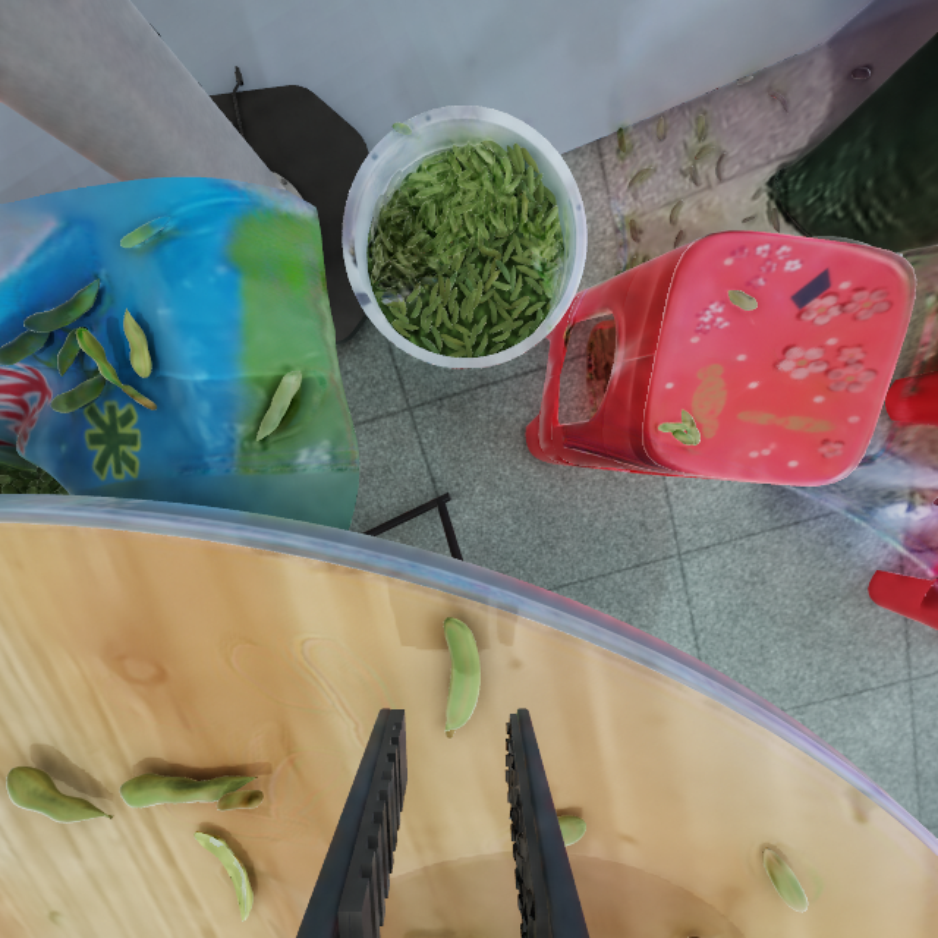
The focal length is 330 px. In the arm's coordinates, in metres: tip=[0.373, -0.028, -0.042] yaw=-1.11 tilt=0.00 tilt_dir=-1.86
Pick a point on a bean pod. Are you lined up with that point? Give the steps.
Bean pod: at (463, 652)
Spot straight below the gripper: (457, 673)
Error right in the picture: about 0.002 m
Error up in the picture: about 0.009 m
Picture right, in the arm's axes = (cos(yaw), sin(yaw)) = (cos(-1.11), sin(-1.11)) = (0.445, -0.896)
Picture up, in the arm's axes = (-sin(yaw), cos(yaw)) = (0.896, 0.445)
Move = error right * picture right + error up * picture up = 0.002 * (0.445, -0.896) + 0.009 * (0.896, 0.445) = (0.009, 0.002) m
New position = tip + move = (0.373, -0.028) + (0.009, 0.002) = (0.382, -0.026) m
Distance to move = sqrt(0.009^2 + 0.002^2) = 0.009 m
Lined up (within 0.02 m)? 0.009 < 0.02, so yes
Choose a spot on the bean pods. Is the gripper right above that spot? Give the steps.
Bean pods: at (59, 320)
Spot straight below the gripper: (457, 673)
Error right in the picture: about -0.231 m
Error up in the picture: about 0.147 m
Picture right, in the arm's axes = (cos(yaw), sin(yaw)) = (cos(-1.11), sin(-1.11)) = (0.445, -0.896)
Picture up, in the arm's axes = (-sin(yaw), cos(yaw)) = (0.896, 0.445)
Move = error right * picture right + error up * picture up = -0.231 * (0.445, -0.896) + 0.147 * (0.896, 0.445) = (0.029, 0.272) m
New position = tip + move = (0.373, -0.028) + (0.029, 0.272) = (0.402, 0.244) m
Distance to move = sqrt(0.029^2 + 0.272^2) = 0.274 m
Lined up (within 0.02 m)? 0.274 >= 0.02, so no
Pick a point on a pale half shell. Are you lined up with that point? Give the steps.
Pale half shell: at (244, 891)
Spot straight below the gripper: (457, 673)
Error right in the picture: about -0.096 m
Error up in the picture: about -0.115 m
Picture right, in the arm's axes = (cos(yaw), sin(yaw)) = (cos(-1.11), sin(-1.11)) = (0.445, -0.896)
Picture up, in the arm's axes = (-sin(yaw), cos(yaw)) = (0.896, 0.445)
Move = error right * picture right + error up * picture up = -0.096 * (0.445, -0.896) + (-0.115) * (0.896, 0.445) = (-0.146, 0.035) m
New position = tip + move = (0.373, -0.028) + (-0.146, 0.035) = (0.227, 0.007) m
Distance to move = sqrt((-0.146)^2 + 0.035^2) = 0.150 m
Lined up (within 0.02 m)? 0.150 >= 0.02, so no
